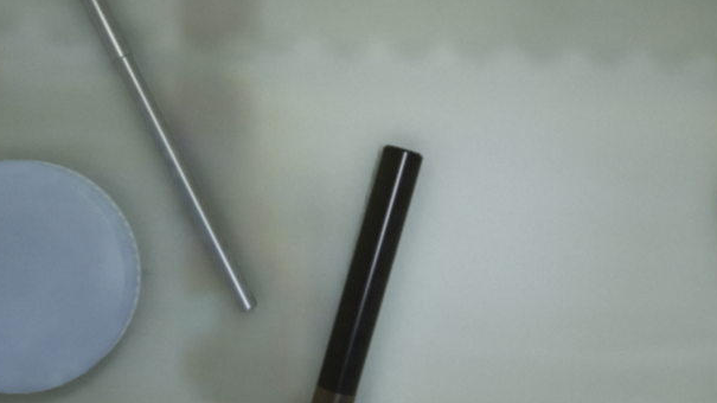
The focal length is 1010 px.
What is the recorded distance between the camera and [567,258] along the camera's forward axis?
14.59 inches

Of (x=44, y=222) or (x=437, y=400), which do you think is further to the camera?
(x=437, y=400)

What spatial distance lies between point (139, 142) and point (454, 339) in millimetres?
135

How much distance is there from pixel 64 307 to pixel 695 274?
226 millimetres

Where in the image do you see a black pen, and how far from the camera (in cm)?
[362,321], 35.3 cm

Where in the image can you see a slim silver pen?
(145, 107)

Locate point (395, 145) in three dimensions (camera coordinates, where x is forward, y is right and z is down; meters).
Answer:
(0.366, 0.013, -0.020)

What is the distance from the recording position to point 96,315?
0.335 meters

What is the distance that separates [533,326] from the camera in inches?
14.60

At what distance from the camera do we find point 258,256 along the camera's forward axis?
1.200ft

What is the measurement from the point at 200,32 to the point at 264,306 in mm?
101

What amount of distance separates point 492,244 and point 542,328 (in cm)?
3.6

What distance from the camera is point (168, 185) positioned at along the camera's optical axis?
36.3 centimetres

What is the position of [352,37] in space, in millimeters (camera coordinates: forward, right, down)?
(365, -2, -59)

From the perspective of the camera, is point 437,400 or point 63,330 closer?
point 63,330

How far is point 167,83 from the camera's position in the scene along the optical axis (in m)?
0.362

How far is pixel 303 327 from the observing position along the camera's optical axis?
36.7 cm

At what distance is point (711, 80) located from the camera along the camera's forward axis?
0.371 m
